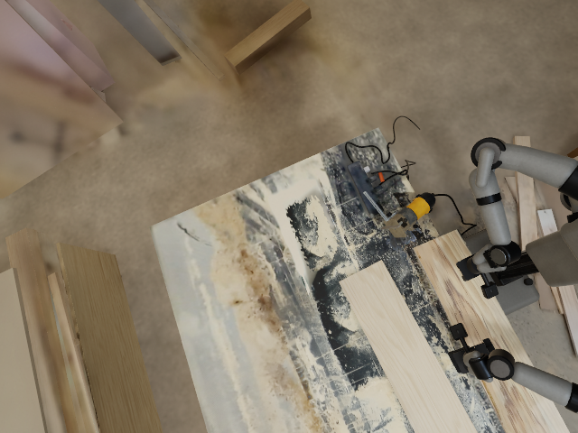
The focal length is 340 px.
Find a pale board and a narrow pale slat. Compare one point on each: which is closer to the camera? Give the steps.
Pale board: pixel (436, 409), depth ~ 115.9 cm
Narrow pale slat: pixel (570, 315), depth ~ 196.0 cm
Comparison: 115.9 < 196.0
Answer: pale board
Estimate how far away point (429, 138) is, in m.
2.399
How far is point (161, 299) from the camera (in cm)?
231.8
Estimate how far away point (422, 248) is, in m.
1.305
